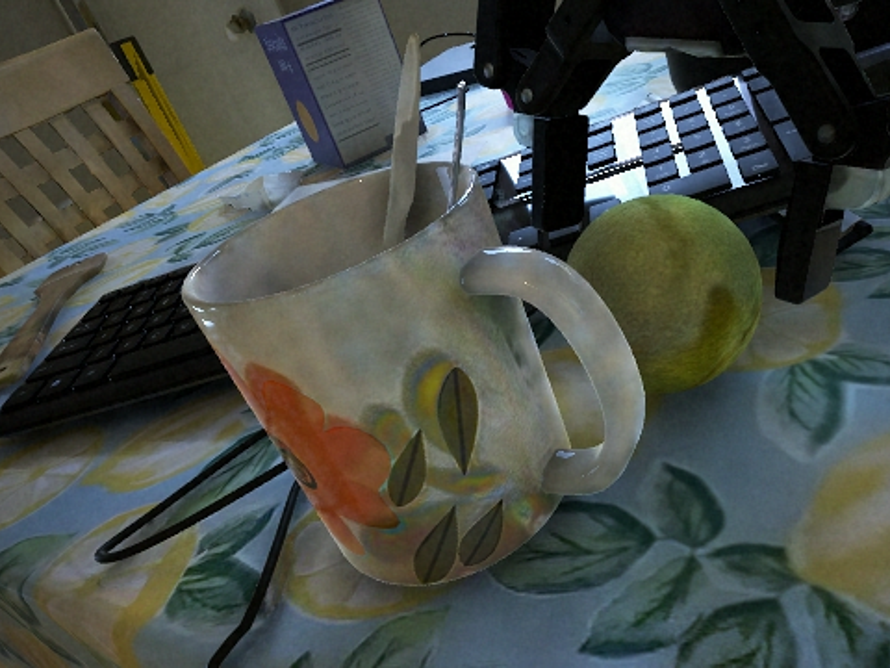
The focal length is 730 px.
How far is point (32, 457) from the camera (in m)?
0.366
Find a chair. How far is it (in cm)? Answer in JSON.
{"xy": [75, 69], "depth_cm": 105.4}
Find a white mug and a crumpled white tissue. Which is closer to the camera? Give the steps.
White mug: pixel (442, 483), depth: about 19.0 cm
Crumpled white tissue: pixel (249, 197), depth: about 65.6 cm
Comparison: 19.0 < 65.6
Closer: white mug
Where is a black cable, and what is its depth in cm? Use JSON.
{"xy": [104, 559], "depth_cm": 24.7}
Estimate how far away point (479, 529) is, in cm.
20.0
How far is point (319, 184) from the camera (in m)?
0.665
